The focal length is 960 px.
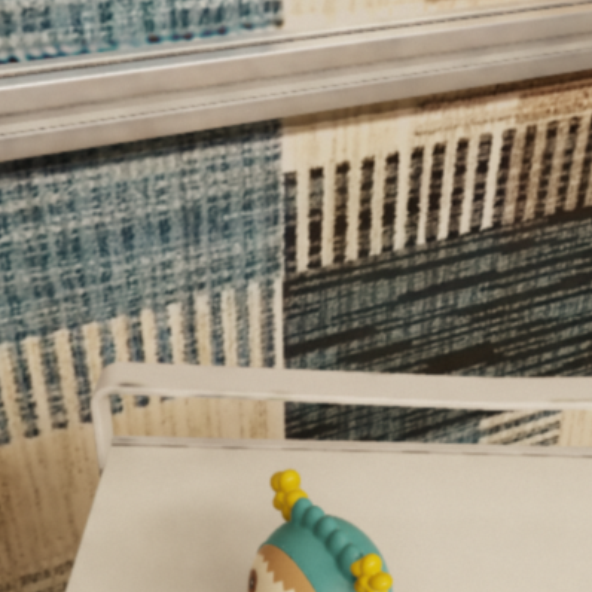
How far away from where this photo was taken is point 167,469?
0.247 metres

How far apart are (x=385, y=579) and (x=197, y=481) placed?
0.096 m

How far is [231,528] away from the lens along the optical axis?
229mm

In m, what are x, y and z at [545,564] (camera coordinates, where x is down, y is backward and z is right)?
(0.062, -0.219, 0.057)

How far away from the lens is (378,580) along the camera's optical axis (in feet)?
0.512

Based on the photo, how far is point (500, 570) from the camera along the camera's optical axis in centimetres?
21.7

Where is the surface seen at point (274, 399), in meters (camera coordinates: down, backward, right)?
(0.026, -0.236, -0.005)

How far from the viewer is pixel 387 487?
24.1cm

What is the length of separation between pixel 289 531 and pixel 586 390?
0.101m

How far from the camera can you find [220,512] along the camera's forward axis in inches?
9.20

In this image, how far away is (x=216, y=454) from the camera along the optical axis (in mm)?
252

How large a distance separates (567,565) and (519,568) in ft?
0.036

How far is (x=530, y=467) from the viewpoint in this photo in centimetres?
24.7

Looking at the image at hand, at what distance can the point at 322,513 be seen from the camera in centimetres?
16.9

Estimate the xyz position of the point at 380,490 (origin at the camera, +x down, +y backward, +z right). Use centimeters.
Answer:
(4.9, -24.0, 2.1)
